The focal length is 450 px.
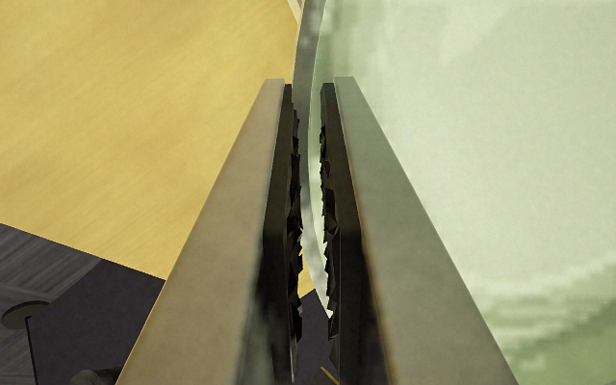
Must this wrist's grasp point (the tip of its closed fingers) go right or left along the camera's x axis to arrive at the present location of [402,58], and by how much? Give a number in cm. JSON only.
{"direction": "right", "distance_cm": 2.2}

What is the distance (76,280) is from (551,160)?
1769mm

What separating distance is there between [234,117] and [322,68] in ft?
0.805

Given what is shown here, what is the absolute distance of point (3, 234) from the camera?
1.301 metres

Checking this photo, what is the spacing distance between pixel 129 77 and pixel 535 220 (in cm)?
23.0

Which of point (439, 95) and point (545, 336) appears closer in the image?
point (439, 95)

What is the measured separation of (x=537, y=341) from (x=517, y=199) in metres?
0.061

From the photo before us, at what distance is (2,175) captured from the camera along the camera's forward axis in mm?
276

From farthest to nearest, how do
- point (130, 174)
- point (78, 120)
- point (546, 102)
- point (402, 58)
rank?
point (130, 174)
point (78, 120)
point (546, 102)
point (402, 58)

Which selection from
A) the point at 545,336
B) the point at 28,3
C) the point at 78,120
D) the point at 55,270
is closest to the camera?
the point at 545,336

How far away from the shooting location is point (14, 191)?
0.948 feet

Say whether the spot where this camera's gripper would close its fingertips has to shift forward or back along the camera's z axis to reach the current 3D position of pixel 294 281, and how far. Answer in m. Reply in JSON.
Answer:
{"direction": "back", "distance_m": 0.045}

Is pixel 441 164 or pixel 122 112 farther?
pixel 122 112

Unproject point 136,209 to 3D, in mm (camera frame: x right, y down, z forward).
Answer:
(-136, 13, 357)

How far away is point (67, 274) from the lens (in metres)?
1.575

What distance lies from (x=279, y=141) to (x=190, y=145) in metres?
0.285

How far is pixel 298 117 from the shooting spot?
0.076 m

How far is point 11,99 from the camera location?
9.60 inches

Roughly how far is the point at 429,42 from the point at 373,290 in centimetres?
8.9

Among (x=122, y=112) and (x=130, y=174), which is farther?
(x=130, y=174)

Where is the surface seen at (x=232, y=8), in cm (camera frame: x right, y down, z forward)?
(-4.4, -10.8, 26.6)

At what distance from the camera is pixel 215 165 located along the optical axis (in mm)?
362

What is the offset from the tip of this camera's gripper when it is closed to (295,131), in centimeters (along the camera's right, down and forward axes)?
(-0.2, 0.2, -2.2)

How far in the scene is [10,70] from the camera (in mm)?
232

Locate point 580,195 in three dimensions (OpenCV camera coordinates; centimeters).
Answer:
(9.1, 0.1, 15.1)

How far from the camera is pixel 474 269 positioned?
0.150 metres

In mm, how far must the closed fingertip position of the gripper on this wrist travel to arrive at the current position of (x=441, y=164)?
50
